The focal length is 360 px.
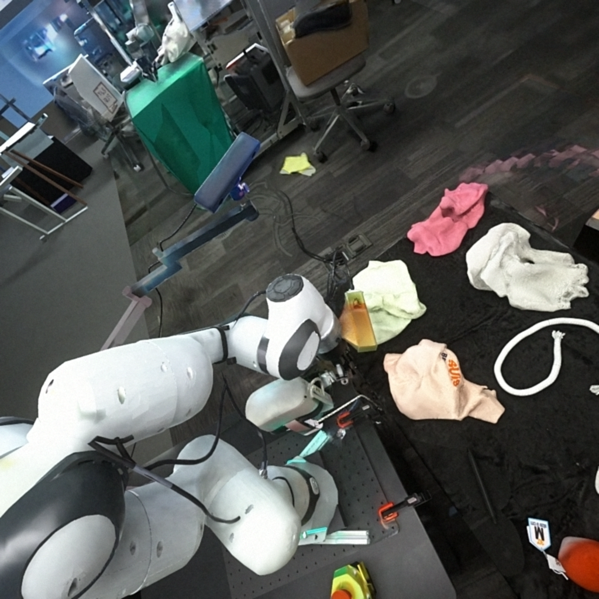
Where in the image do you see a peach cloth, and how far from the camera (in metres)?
(417, 395), 0.832 metres

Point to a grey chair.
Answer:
[302,93]

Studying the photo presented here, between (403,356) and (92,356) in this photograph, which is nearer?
(92,356)

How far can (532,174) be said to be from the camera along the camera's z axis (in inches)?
77.81

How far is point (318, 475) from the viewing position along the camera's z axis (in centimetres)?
83.5

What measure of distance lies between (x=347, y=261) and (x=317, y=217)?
44.7 centimetres

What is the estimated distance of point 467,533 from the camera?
143.2 cm

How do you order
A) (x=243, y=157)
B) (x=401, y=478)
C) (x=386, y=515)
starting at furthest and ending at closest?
(x=401, y=478), (x=386, y=515), (x=243, y=157)

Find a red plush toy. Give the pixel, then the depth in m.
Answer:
(574, 556), 0.613 m

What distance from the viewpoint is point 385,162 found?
245.1 cm

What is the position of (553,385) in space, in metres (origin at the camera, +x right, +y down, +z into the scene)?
(0.548, 0.186, 0.784)

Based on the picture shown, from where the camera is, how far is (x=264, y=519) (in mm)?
522

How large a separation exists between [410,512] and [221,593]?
0.524 metres

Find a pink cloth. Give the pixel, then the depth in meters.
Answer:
[448,235], 1.015 meters

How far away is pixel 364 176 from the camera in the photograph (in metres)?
2.470

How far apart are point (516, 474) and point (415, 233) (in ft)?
2.087

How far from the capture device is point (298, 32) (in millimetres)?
1973

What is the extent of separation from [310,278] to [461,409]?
155.8 centimetres

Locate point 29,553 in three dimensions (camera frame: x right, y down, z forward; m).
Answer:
(-0.195, 0.184, 0.263)

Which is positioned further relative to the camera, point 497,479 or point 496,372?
point 496,372

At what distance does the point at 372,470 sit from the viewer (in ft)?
2.887

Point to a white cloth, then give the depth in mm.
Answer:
(503, 268), 851 mm
